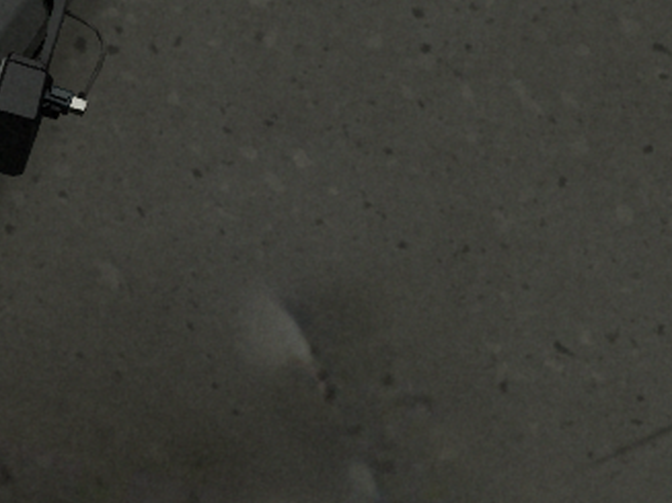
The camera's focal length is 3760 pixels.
Prompt: Give the depth of the spot at (68, 109) relative to the camera. I need it in meters. Format: JSON
Response: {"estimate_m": 1.89}

Prompt: Give the depth of the spot at (54, 95) relative to the camera. I need it in meters. Format: JSON
Response: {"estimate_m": 1.88}

Prompt: Give the depth of the spot at (3, 9) relative to the camera. I need it in meters. Format: JSON
Response: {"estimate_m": 2.77}

Prompt: Give the depth of the spot at (29, 35) relative to the camera. I need it in meters. Format: JSON
Response: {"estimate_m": 2.82}

Prompt: Give the depth of the spot at (7, 21) relative to the camera. I need it in meters. Format: JSON
Response: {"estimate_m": 2.77}

